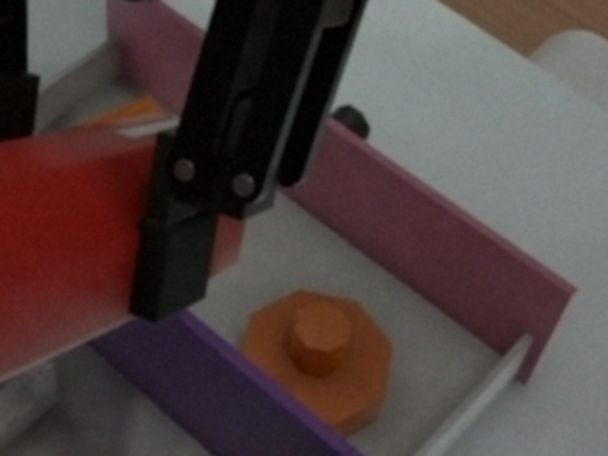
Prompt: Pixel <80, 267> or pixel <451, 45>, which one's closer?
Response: Pixel <80, 267>.

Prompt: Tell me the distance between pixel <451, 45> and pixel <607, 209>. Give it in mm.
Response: 106 mm.

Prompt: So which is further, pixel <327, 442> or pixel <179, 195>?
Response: Pixel <327, 442>.

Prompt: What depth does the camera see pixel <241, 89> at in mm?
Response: 188 mm.

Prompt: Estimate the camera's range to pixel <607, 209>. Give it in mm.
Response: 494 mm.

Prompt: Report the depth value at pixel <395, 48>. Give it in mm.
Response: 538 mm.

